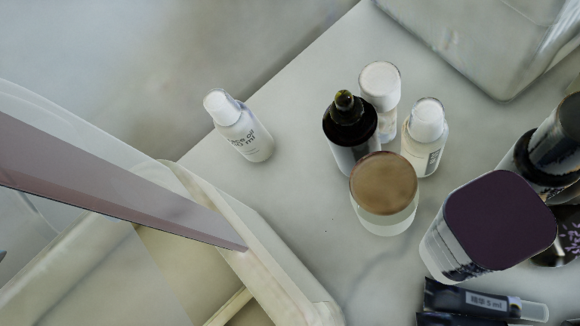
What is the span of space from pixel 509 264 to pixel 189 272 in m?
0.192

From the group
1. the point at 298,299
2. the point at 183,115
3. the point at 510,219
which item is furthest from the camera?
the point at 183,115

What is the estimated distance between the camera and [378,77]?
0.919ft

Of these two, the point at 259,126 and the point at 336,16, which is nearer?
the point at 259,126

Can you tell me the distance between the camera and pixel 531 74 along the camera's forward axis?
1.045 feet

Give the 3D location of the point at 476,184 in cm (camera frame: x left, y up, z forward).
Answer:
(-8.7, -1.0, 17.9)

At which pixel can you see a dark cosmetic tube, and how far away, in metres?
[486, 307], 0.292 metres

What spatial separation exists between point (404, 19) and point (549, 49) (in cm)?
14.2

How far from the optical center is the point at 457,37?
336mm

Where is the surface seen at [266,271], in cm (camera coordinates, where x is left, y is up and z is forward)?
(1.3, -6.0, 21.1)

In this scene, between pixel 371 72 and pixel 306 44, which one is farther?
pixel 306 44

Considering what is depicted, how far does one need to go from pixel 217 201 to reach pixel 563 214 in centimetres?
26.3

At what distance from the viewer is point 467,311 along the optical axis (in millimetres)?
298

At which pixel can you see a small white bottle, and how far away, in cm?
[260, 143], 36.3 cm

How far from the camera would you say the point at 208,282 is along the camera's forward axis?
25.5 cm

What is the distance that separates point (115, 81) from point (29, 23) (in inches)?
3.08

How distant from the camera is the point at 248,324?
0.239 m

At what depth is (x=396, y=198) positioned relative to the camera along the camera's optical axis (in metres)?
0.259

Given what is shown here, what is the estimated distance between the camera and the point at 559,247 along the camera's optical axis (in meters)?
0.293
